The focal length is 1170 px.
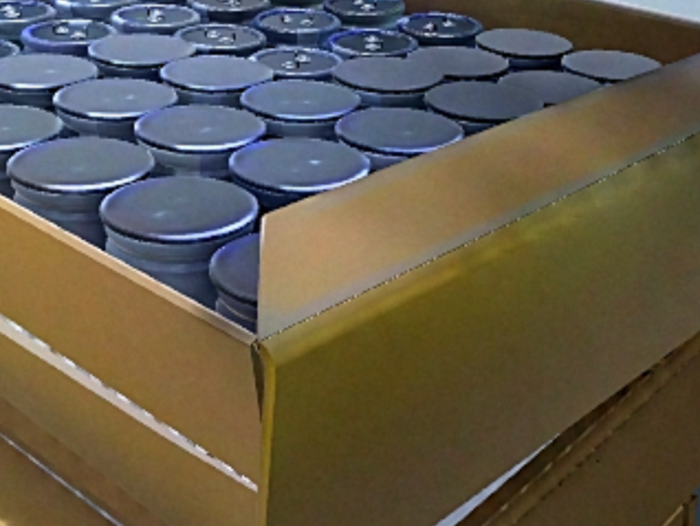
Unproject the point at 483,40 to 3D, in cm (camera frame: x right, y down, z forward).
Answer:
(5.5, -9.2, 47.6)

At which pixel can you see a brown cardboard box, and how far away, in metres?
(417, 375), 0.257 metres

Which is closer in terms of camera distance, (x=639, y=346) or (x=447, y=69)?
(x=639, y=346)

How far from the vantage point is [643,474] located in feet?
1.493

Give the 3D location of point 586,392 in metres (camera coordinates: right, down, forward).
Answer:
(0.067, 0.037, 0.333)

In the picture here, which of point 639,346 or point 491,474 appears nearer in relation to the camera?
point 491,474

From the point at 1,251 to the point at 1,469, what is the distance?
0.184ft

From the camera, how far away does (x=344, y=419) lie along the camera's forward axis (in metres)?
0.243

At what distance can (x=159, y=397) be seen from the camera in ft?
0.845

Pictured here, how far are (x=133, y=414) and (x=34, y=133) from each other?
11.9 cm

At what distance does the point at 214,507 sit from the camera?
26.3 cm

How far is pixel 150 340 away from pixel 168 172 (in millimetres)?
111

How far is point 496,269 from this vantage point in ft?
0.864

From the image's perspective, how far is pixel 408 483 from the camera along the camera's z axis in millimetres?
274

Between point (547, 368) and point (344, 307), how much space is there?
0.301ft

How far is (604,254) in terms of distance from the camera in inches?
11.91

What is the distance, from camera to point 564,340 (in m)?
0.307

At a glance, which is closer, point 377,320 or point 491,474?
point 377,320
